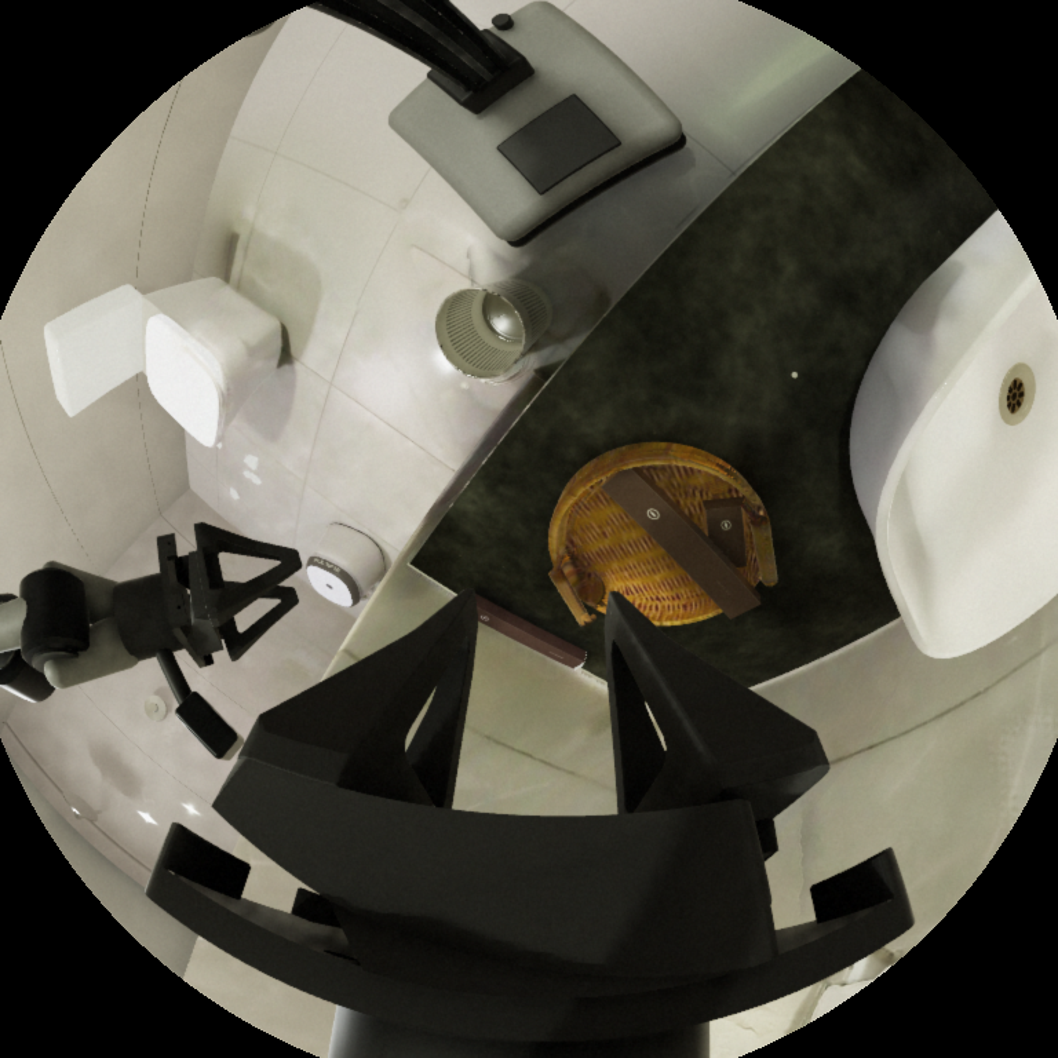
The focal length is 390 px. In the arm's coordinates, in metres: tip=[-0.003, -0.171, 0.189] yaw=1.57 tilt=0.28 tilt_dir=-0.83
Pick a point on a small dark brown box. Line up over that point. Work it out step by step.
Small dark brown box: pixel (729, 522)
Spot straight below the gripper: (607, 370)
Error right in the picture ≈ 0.124 m
Error up in the picture ≈ -0.113 m
Picture right, in the arm's axes = (cos(yaw), sin(yaw)) = (cos(1.57), sin(1.57)) = (0.001, 1.000)
Picture up, in the arm's axes = (-sin(yaw), cos(yaw)) = (-1.000, 0.001)
Move = error right × picture right + error up × picture up = 0.124 × (0.001, 1.000) + (-0.113) × (-1.000, 0.001) = (0.113, 0.124) m
Goal = tip + move = (-0.003, -0.171) + (0.113, 0.124) = (0.110, -0.047) m
Distance to move = √(0.113² + 0.124²) = 0.168 m
Lined up already (within 0.02 m)? 0.168 ≥ 0.02, so no
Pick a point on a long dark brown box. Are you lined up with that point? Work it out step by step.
Long dark brown box: pixel (681, 536)
Spot straight below the gripper: (607, 370)
Error right in the picture ≈ 0.081 m
Error up in the picture ≈ -0.127 m
Picture right, in the arm's axes = (cos(yaw), sin(yaw)) = (cos(1.57), sin(1.57)) = (0.001, 1.000)
Picture up, in the arm's axes = (-sin(yaw), cos(yaw)) = (-1.000, 0.001)
Move = error right × picture right + error up × picture up = 0.081 × (0.001, 1.000) + (-0.127) × (-1.000, 0.001) = (0.127, 0.081) m
Goal = tip + move = (-0.003, -0.171) + (0.127, 0.081) = (0.124, -0.090) m
Distance to move = √(0.127² + 0.081²) = 0.151 m
Lined up (within 0.02 m)? 0.151 ≥ 0.02, so no
